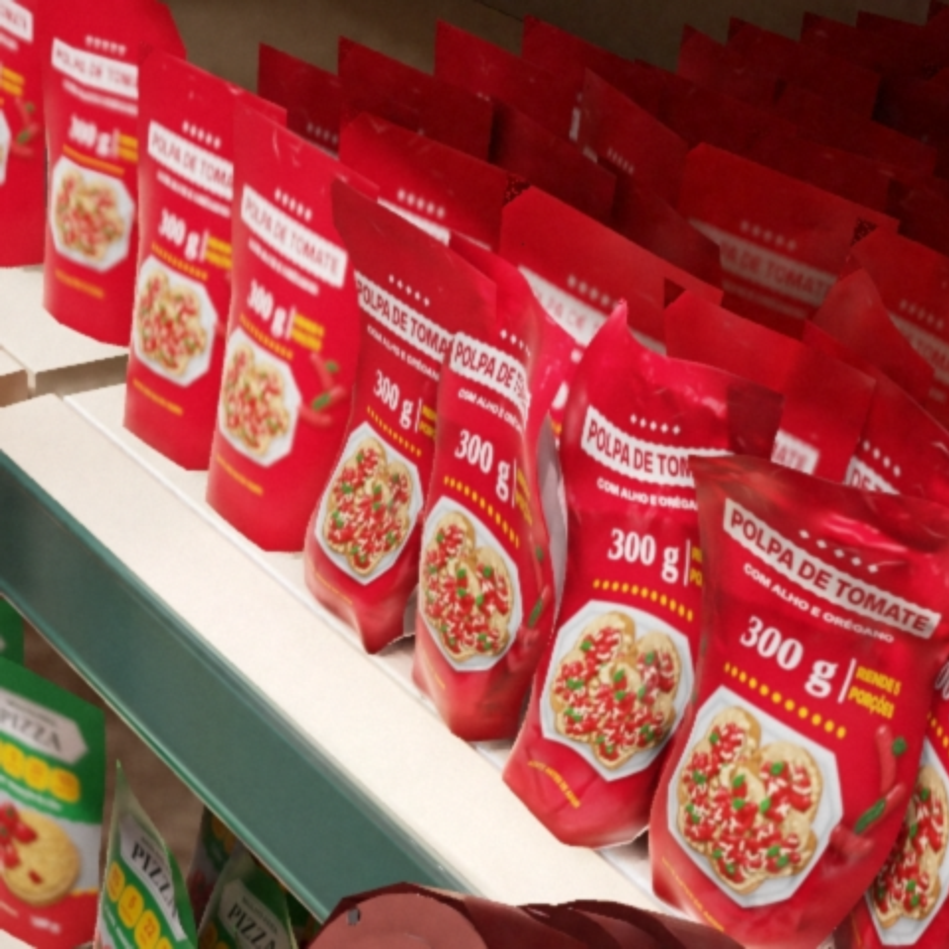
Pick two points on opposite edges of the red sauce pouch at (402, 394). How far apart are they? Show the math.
True size ≈ 16.6 cm
Endpoints: (385, 646), (415, 225)
Size in pixels = √((415 − 385)² + (646 − 225)²) = 422 px
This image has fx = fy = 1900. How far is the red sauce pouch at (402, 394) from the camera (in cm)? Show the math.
Depth = focal length × true size ÷ size in pixels = 1900 × 16.6 ÷ 422 = 74.7 cm
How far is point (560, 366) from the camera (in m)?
0.623
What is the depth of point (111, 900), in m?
1.013
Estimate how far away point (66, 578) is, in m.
0.833
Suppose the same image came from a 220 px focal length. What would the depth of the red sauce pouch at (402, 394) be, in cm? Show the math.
Depth = focal length × true size ÷ size in pixels = 220 × 16.6 ÷ 422 = 8.7 cm
